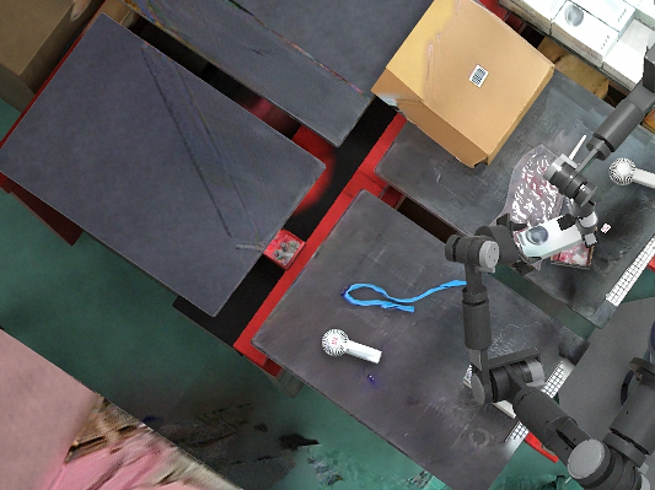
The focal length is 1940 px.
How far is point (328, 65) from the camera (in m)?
4.619
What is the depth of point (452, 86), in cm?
442.1
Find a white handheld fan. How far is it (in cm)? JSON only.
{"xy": [626, 165], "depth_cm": 449.3}
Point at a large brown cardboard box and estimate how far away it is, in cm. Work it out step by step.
Pixel: (481, 66)
Edges: (408, 36), (521, 119)
Apparent span = √((521 - 408)² + (119 - 36)²) = 140 px
Actual span ≈ 32.7 cm
Depth = focal length · actual span / apparent span = 1940 · 32.7 / 140 = 453.1 cm
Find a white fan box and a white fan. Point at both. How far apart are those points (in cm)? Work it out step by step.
White fan box: at (581, 23), depth ≈ 448.5 cm
White fan: at (365, 351), depth ≈ 445.0 cm
Offset in the image plane ≈ 90.6 cm
Depth offset = 448.5 - 445.0 = 3.5 cm
Straight-line distance = √(offset in the image plane² + depth offset²) = √(90.6² + 3.5²) = 90.7 cm
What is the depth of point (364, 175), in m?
4.603
